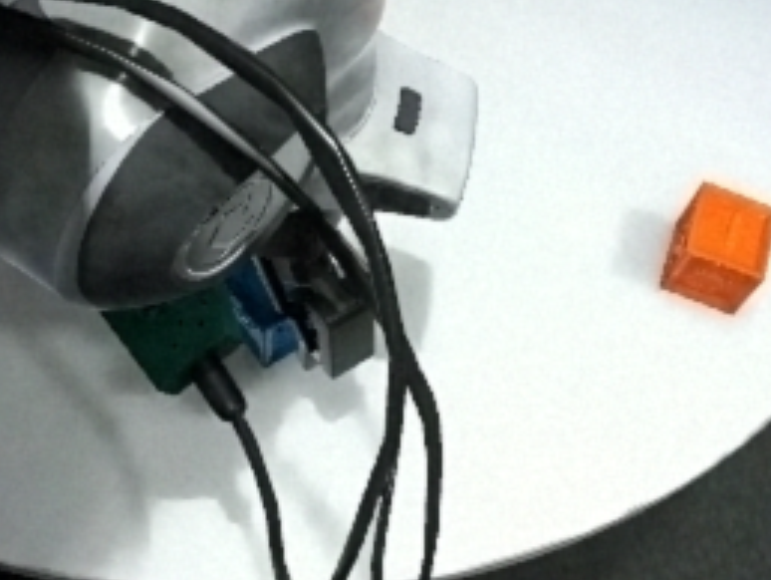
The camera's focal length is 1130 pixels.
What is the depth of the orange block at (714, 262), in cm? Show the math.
Physical size ≈ 7.3 cm
Edge pixels: (700, 301), (741, 194)
Size in pixels = √((741 - 700)² + (301 - 194)²) = 115 px
Depth = focal length × physical size / size in pixels = 1130 × 7.3 / 115 = 71.7 cm
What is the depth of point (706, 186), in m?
0.71
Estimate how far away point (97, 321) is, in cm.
64.7
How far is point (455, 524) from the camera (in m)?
0.66
